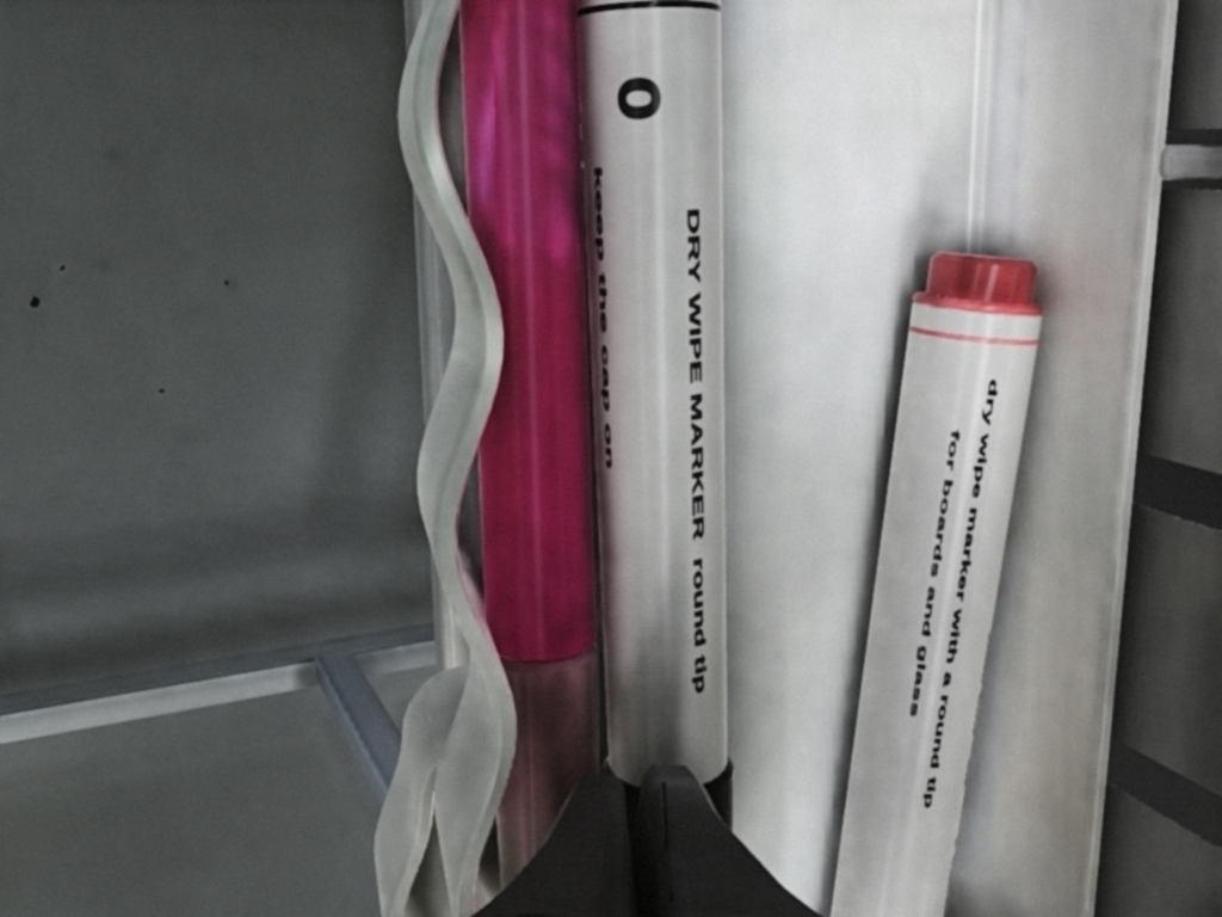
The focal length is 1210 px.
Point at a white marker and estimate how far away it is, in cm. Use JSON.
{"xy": [956, 460], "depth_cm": 15.7}
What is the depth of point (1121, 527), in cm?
15.2
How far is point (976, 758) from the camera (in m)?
0.183
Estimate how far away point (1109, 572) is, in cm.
15.4
